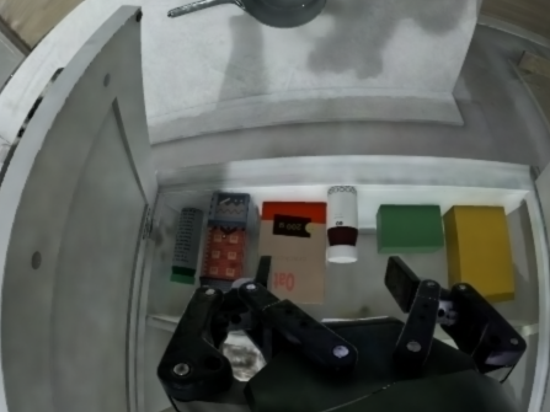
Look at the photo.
In the real world, the longest dimension of the small white bottle at (x=348, y=234) is about 4 in.
The real-world distance between the small white bottle at (x=348, y=234) and the cupboard door at (x=99, y=142) is approximately 13 in.
The depth of the cupboard door at (x=99, y=142) is 6 in.
The small white bottle at (x=348, y=234) has a width of 2 in.
